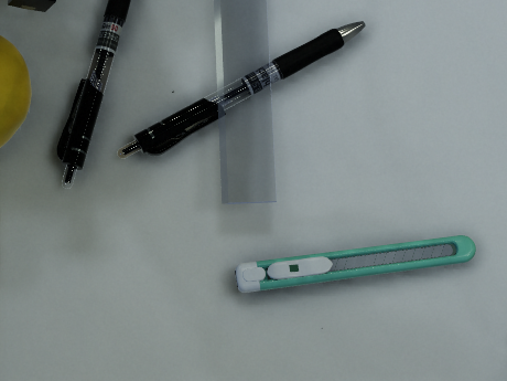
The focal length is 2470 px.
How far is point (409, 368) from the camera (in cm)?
127.3
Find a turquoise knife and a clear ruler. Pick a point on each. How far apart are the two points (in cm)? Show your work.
Turquoise knife: at (423, 251), depth ≈ 128.6 cm
Clear ruler: at (251, 173), depth ≈ 127.8 cm
Offset across the image ≈ 9.8 cm
Depth offset = 128.6 - 127.8 = 0.8 cm
Straight-line distance = √(offset across the image² + depth offset²) = √(9.8² + 0.8²) = 9.8 cm
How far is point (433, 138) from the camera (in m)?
1.312
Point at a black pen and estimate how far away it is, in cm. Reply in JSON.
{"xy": [108, 36], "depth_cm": 130.4}
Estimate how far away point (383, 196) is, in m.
1.300
